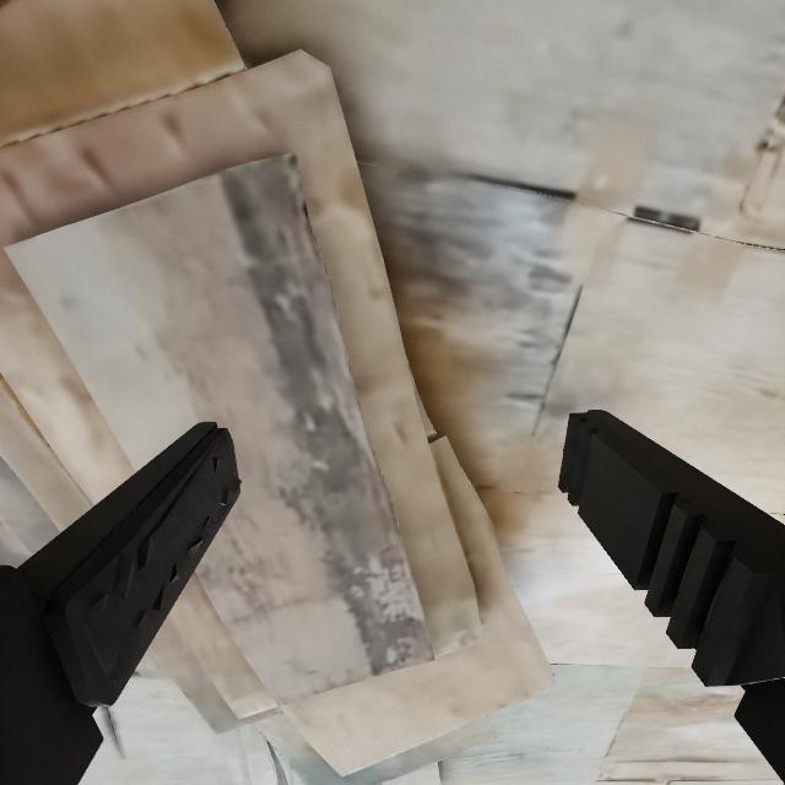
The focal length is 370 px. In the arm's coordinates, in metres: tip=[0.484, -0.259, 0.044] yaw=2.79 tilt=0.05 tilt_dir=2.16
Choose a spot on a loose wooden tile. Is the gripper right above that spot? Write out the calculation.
Loose wooden tile: at (71, 173)
Going straight down, the gripper lands at: (392, 390)
Gap right in the picture ≈ -0.070 m
Gap up in the picture ≈ 0.053 m
Picture right, in the arm's axes = (cos(yaw), sin(yaw)) = (cos(2.79), sin(2.79)) = (-0.939, 0.344)
Picture up, in the arm's axes = (-sin(yaw), cos(yaw)) = (-0.344, -0.939)
Move = gap right × picture right + gap up × picture up = -0.070 × (-0.939, 0.344) + 0.053 × (-0.344, -0.939) = (0.047, -0.074) m
Goal = tip + move = (0.484, -0.259) + (0.047, -0.074) = (0.531, -0.333) m
Length of the move = √(0.047² + (-0.074)²) = 0.088 m
Lined up (within 0.02 m)? 0.088 ≥ 0.02, so no
